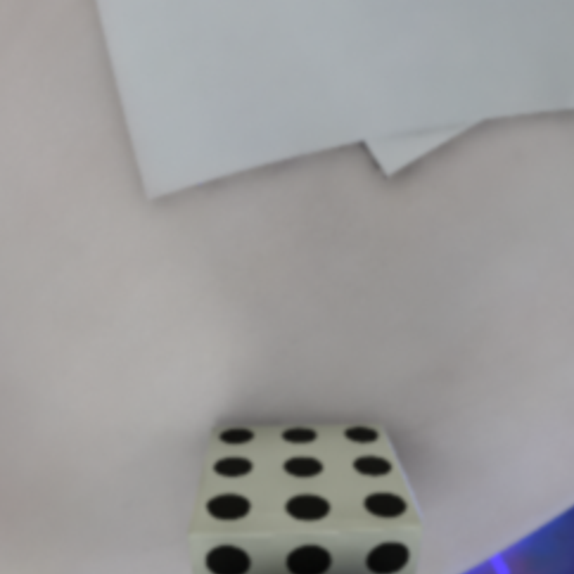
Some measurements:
> How far into the scene is the spot at pixel 98,373, counting from the camera, in centimeters?
around 15.8 centimetres
> What's the range from the camera to the spot at pixel 250,115, in centimeters?
around 14.2 centimetres
> The spot at pixel 546,214 is how far from the camera, in centimeters?
around 15.2 centimetres
> What's the depth of the spot at pixel 69,39 in this frame, in centimeters?
around 13.7 centimetres
> How far are the spot at pixel 283,345 and the spot at pixel 98,373 from each other, in centimeters?
around 6.1 centimetres
> how far away is the spot at pixel 283,345 from the camera in this shot
Use centimeters.
around 15.8 centimetres
> Tell me how far into the scene the spot at pixel 181,432 sits, measured from the camera. Use centimeters.
around 16.3 centimetres
